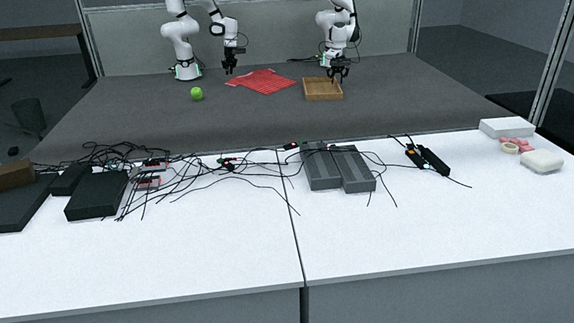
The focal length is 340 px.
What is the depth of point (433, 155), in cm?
139.9
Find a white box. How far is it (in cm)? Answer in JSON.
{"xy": [501, 125], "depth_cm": 156.2}
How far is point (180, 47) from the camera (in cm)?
229.3
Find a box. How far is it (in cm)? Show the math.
Location: (320, 86)
Edges: (304, 89), (340, 87)
Size in the image = sqrt((340 - 304)**2 + (89 - 87)**2) = 36 px
Real size ~ 21.9 cm
Distance = focal length * real size / size in the image = 340 * 21.9 / 36 = 206.8 cm
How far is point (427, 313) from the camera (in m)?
1.107
